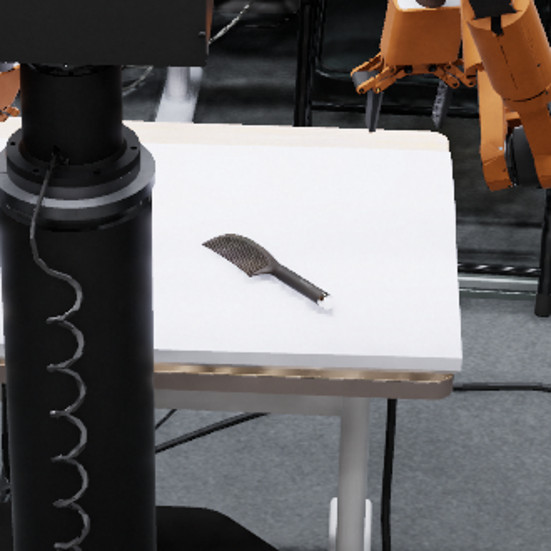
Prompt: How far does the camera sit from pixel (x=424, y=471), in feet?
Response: 12.8 ft.

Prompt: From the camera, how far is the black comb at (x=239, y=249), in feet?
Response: 10.5 ft.

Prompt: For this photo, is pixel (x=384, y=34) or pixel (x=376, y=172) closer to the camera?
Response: Pixel (x=384, y=34).

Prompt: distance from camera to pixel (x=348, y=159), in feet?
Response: 11.2 ft.

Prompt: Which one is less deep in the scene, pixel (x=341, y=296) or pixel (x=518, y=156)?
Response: Pixel (x=518, y=156).

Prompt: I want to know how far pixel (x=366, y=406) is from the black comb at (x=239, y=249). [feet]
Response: 1.5 ft.

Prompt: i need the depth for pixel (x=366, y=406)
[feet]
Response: 11.6 ft.

